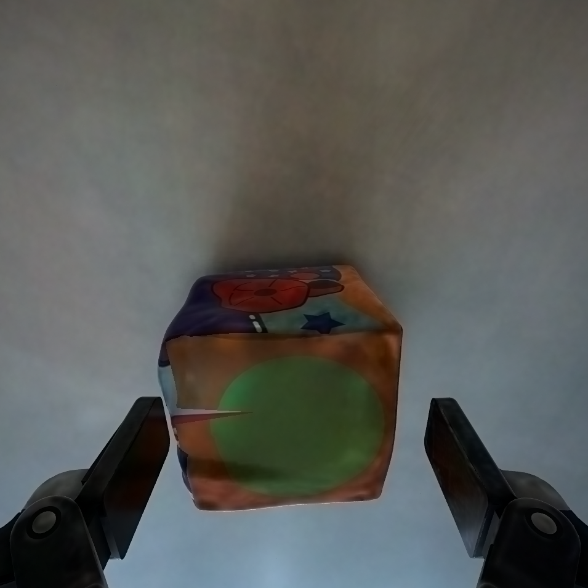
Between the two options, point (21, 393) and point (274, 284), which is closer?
point (274, 284)

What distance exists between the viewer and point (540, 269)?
188 mm

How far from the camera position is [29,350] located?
0.674 feet

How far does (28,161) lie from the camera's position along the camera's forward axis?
0.169 metres

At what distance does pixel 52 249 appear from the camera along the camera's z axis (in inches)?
7.26

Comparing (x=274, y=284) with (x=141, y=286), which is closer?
(x=274, y=284)

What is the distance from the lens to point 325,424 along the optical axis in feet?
0.410

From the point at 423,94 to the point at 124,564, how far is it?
366mm

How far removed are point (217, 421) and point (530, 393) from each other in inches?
7.63

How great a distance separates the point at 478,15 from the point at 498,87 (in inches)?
1.13

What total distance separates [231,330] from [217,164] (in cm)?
9.2

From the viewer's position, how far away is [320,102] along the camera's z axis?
16.1cm

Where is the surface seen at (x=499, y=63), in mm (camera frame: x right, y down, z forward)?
(87, -98, 156)

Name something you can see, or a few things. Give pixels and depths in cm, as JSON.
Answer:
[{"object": "picture cube", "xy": [257, 436], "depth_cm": 12.6}]

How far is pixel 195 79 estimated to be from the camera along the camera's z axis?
158 millimetres

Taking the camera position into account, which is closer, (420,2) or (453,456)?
(453,456)

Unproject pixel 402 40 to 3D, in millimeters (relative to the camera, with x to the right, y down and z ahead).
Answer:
(45, -105, 153)

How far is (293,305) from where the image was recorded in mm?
130
